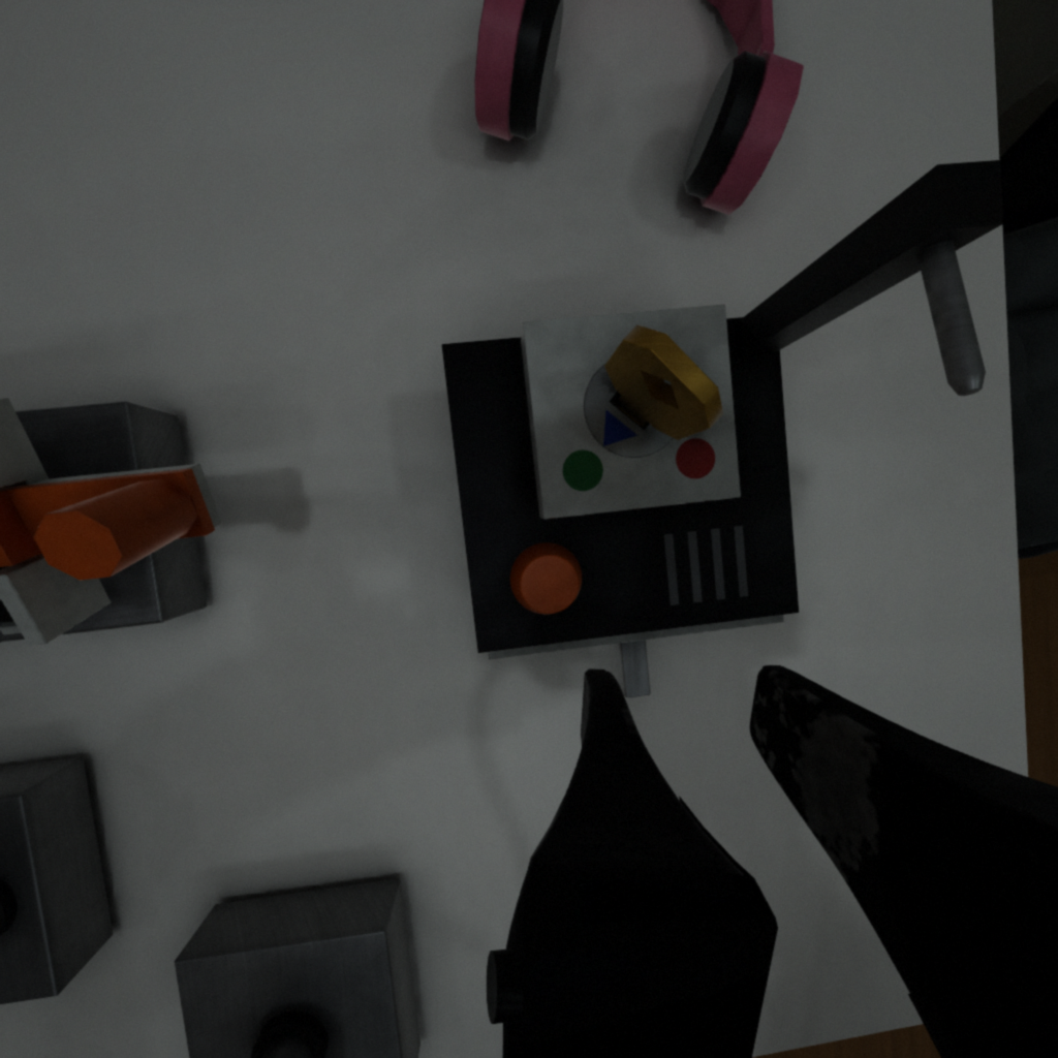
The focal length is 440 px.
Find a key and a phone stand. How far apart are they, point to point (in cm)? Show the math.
Key: at (649, 400), depth ≈ 11.1 cm
Phone stand: at (101, 554), depth ≈ 10.3 cm
Offset across the image ≈ 13.7 cm
Depth offset = 11.1 - 10.3 = 0.8 cm
Total distance = sqrt(offset across the image^2 + depth offset^2) = sqrt(13.7^2 + 0.8^2) = 13.7 cm
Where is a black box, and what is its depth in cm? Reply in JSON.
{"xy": [533, 484], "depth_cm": 14.1}
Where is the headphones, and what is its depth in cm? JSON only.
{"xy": [733, 113], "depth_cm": 15.3}
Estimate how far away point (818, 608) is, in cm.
20.9
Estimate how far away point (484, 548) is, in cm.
14.2
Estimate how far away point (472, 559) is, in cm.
14.2
